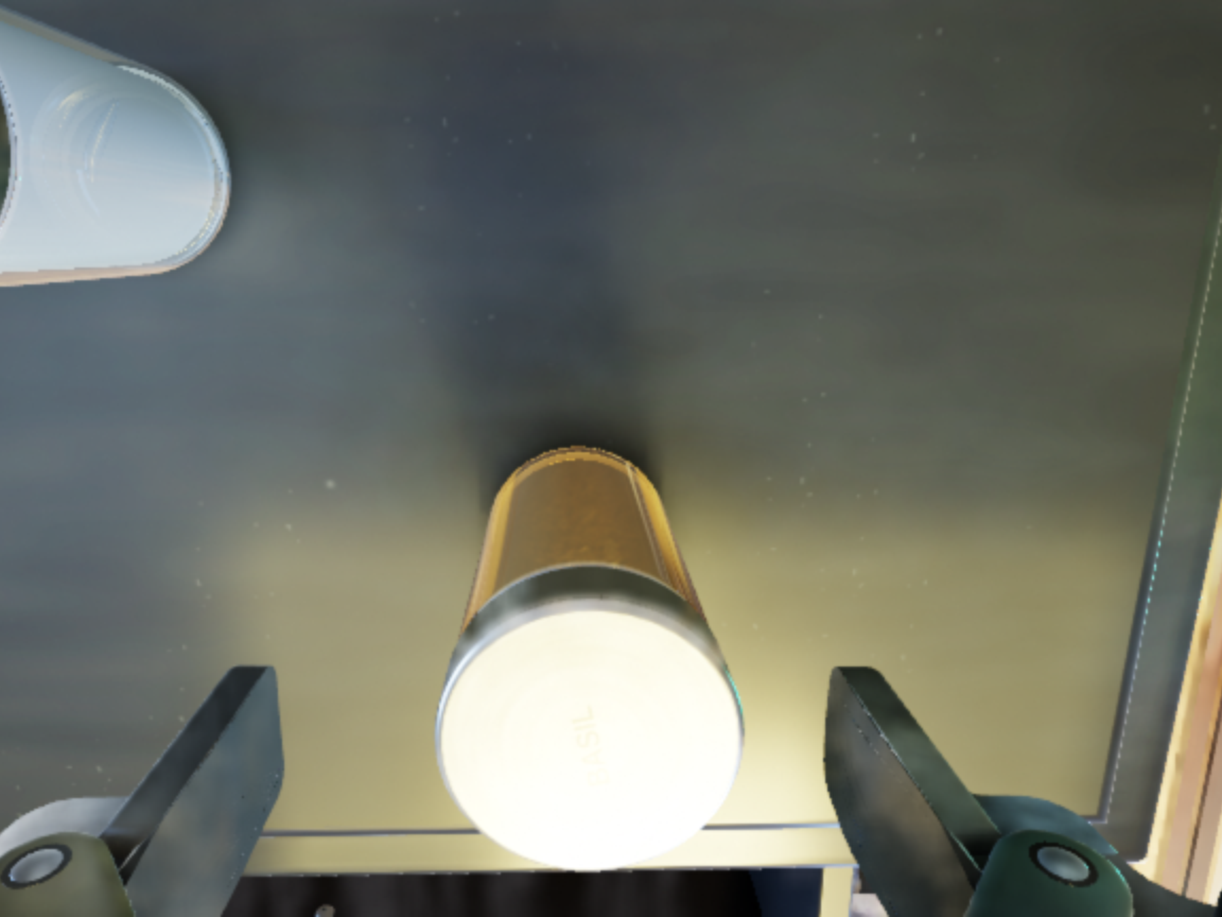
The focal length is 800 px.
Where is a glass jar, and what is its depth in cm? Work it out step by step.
Location: (134, 156)
Endpoints: (74, 279), (93, 42)
Apparent size = sqrt((93 - 74)^2 + (279 - 42)^2) = 238 px
True size ≈ 4.0 cm
Distance = focal length * true size / apparent size = 800 * 4.0 / 238 = 13.4 cm
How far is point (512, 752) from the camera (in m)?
0.114
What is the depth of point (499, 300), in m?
0.187
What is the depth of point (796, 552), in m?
0.204
